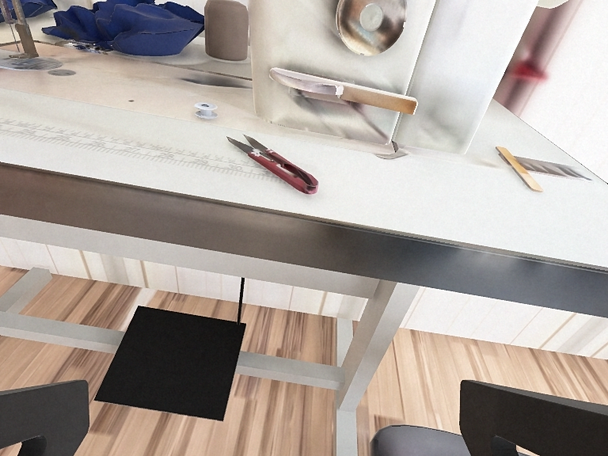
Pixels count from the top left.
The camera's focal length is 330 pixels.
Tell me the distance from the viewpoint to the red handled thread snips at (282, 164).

About 24.8cm.

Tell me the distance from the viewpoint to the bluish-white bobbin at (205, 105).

About 31.3cm.

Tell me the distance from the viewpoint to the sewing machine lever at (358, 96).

About 28.3cm.

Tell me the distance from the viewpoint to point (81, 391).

About 8.5cm.

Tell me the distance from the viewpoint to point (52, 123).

About 25.6cm.

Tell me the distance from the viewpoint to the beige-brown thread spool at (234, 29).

About 48.4cm.

